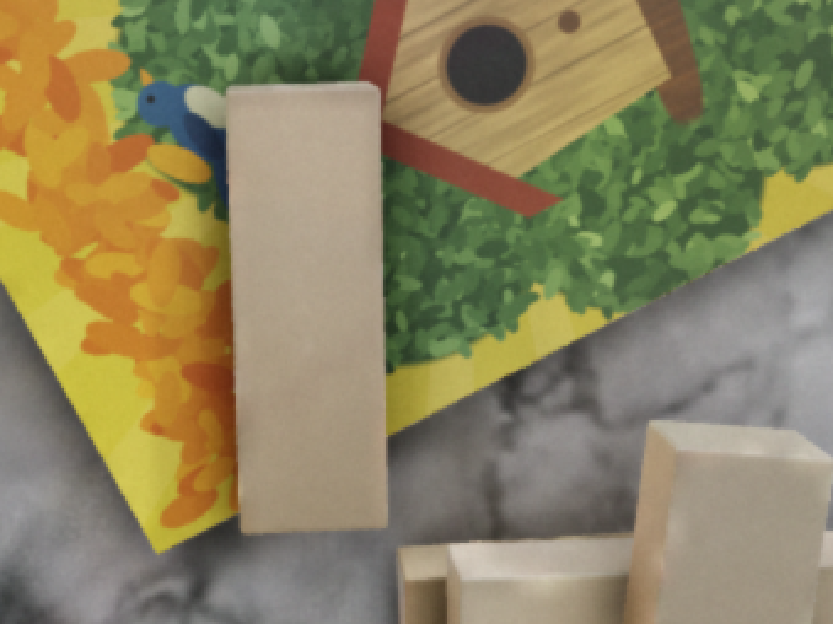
Q1. Let me know the depth of the wooden block located at [330, 416].
A1. 21.3 centimeters

Q2. Longest visible extent of the wooden block located at [330, 416]?
A2. 7.5 centimeters

Q3. How wide does the wooden block located at [330, 416] measure?
A3. 2.5 centimeters

